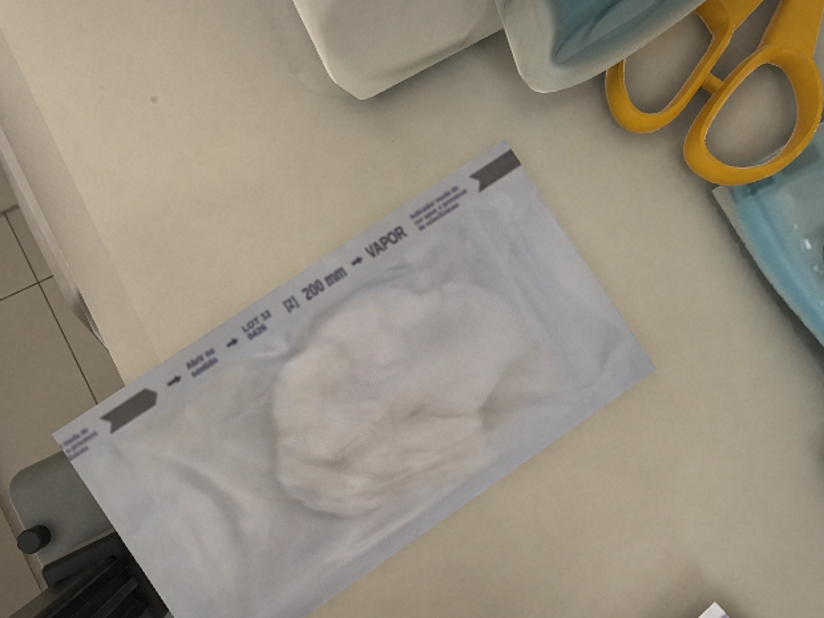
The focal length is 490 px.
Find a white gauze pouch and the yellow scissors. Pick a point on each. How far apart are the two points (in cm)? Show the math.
White gauze pouch: at (497, 309), depth ≈ 16.3 cm
Yellow scissors: at (799, 12), depth ≈ 16.3 cm
Difference across the image ≈ 14.0 cm
Depth difference = 16.3 − 16.3 = 0.0 cm
Total distance = √(difference across the image² + depth difference²) = √(14.0² + 0.0²) = 14.0 cm
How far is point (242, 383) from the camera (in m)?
0.16
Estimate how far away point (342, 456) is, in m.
0.16
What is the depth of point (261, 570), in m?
0.16
